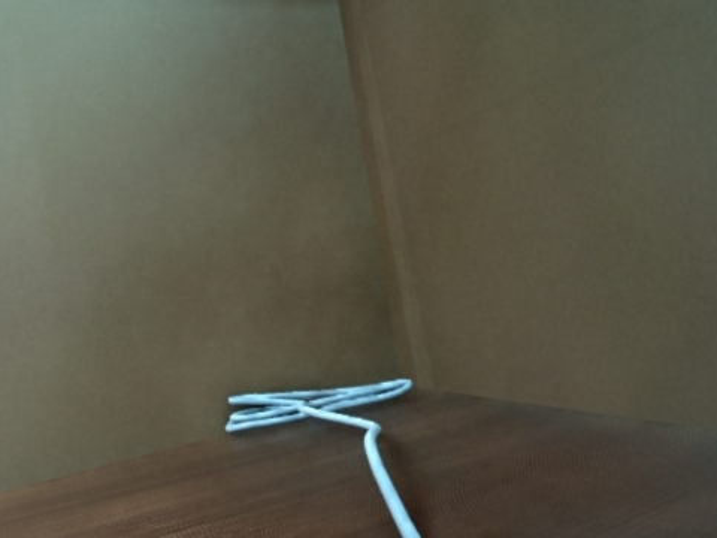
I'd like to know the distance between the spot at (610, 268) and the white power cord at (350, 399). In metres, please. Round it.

About 0.32m apart.

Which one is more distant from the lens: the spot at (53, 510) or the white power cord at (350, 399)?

Farther: the white power cord at (350, 399)

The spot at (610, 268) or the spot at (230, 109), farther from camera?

Looks like the spot at (230, 109).

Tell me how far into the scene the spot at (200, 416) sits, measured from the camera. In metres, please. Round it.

Its depth is about 0.66m.

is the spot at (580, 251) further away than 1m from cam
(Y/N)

N

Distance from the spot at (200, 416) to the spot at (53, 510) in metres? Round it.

I'd say 0.20m.

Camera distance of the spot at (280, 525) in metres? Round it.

Close to 0.37m.

